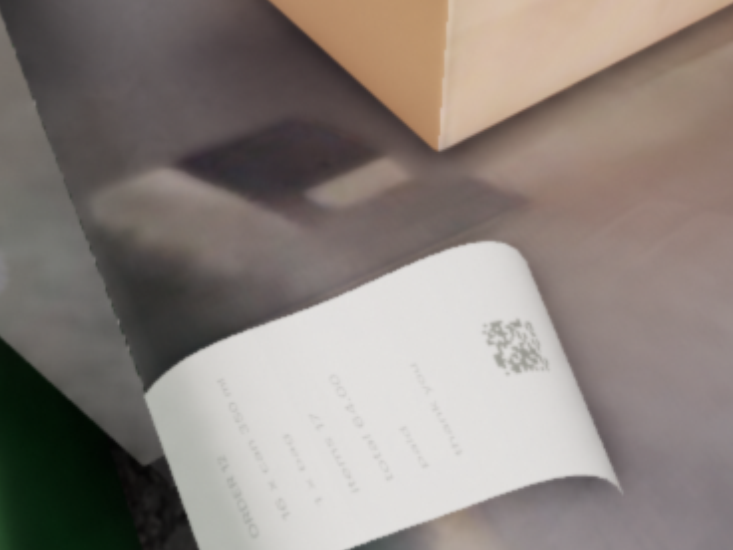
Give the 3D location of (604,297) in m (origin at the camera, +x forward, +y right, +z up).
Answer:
(0.202, 0.079, -0.008)

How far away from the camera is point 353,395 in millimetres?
160

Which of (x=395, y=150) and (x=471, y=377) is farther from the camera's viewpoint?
(x=395, y=150)

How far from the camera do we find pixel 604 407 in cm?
17.9

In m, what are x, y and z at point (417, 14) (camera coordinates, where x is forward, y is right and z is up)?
(0.208, 0.017, 0.092)

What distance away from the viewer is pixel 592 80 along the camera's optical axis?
10.61 inches

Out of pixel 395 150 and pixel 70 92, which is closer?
pixel 395 150

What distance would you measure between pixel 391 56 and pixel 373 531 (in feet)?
0.590

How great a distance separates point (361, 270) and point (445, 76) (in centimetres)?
7.7

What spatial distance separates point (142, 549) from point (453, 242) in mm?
940

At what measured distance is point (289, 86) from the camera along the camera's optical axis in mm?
280

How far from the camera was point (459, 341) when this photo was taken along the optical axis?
0.170 m

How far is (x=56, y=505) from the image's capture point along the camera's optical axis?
67.9 centimetres

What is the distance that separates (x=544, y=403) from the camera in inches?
6.26

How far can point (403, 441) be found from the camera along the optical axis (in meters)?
0.150

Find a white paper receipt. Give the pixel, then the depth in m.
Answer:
(391,433), 0.152 m

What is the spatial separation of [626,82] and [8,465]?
2.204ft

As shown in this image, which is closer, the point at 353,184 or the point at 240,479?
the point at 240,479
